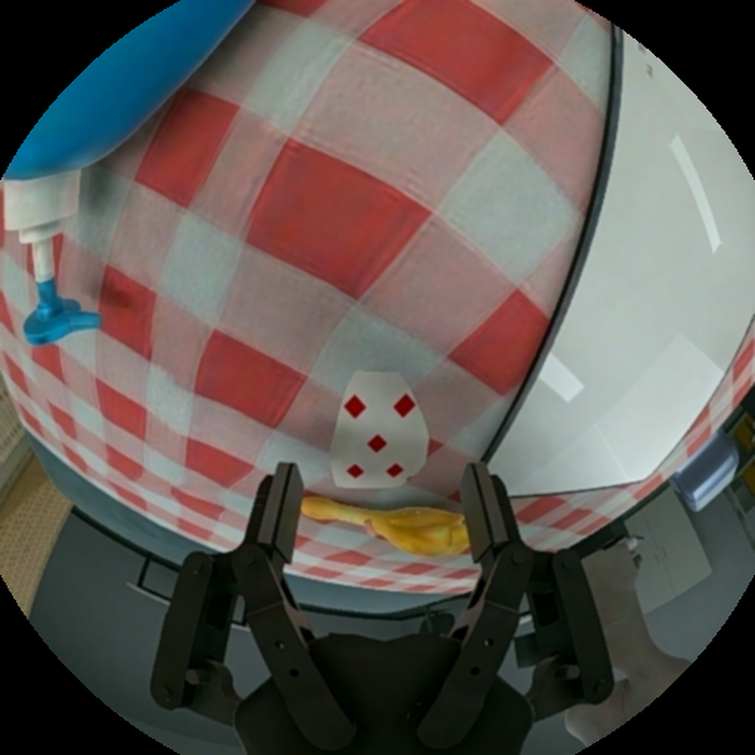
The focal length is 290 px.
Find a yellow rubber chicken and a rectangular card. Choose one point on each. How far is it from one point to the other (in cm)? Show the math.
Yellow rubber chicken: pixel (404, 525), depth ≈ 16.7 cm
Rectangular card: pixel (382, 412), depth ≈ 13.6 cm
Offset in the image plane ≈ 7.8 cm
Depth offset = 16.7 − 13.6 = 3.1 cm
Straight-line distance = √(offset in the image plane² + depth offset²) = √(7.8² + 3.1²) = 8.4 cm
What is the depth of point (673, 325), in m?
0.101
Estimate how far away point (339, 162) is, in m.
0.076
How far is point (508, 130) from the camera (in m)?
0.066
